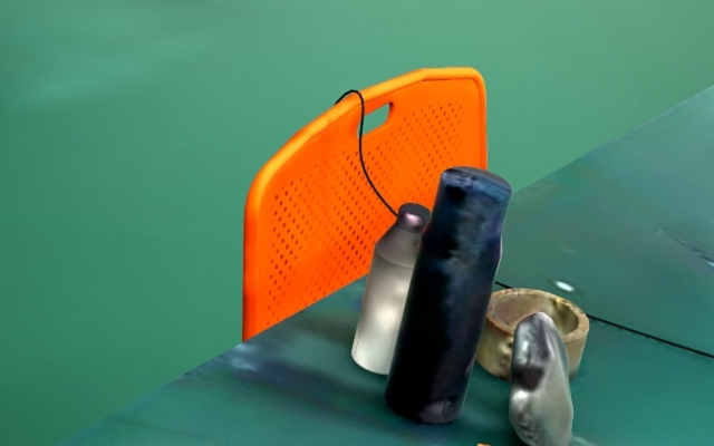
The black flask at 466,221 has a depth from the camera of 1.64 metres.
The distance from the camera to the surface at 701,165 comes out to 2.33 metres.
Straight-line distance, the surface at 362,245 to the black flask at 466,221: 0.47 metres.
Of the surface at 427,186 and the surface at 442,341, the one farther from the camera is the surface at 427,186.
Along the camera's viewing axis, the surface at 527,204 is 2.15 metres out.
From where the picture was taken, the surface at 362,245 is about 2.11 metres away.
The distance from the surface at 701,165 to the surface at 475,253 is 0.74 metres.
The surface at 675,303 has a depth from the camera of 2.01 metres.
